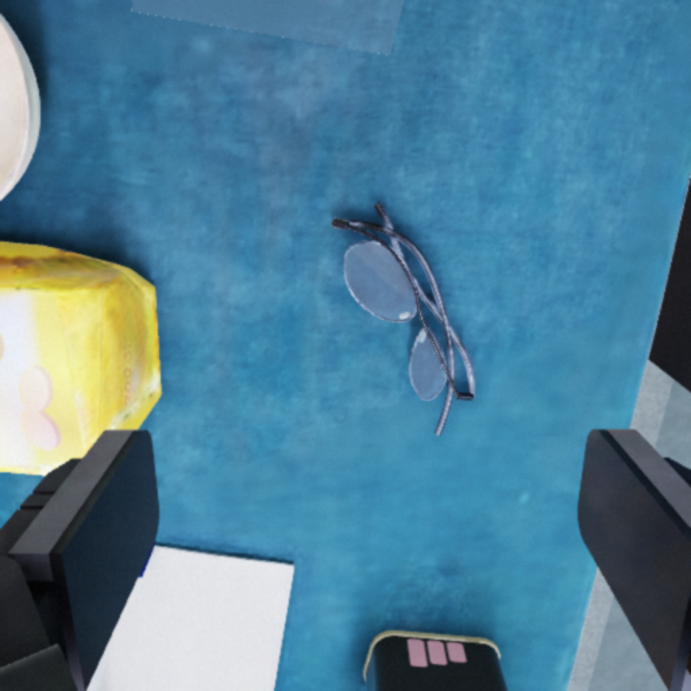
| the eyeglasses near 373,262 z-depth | 340 millimeters. |
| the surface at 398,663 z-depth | 410 millimeters. |
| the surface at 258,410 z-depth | 383 millimeters. |
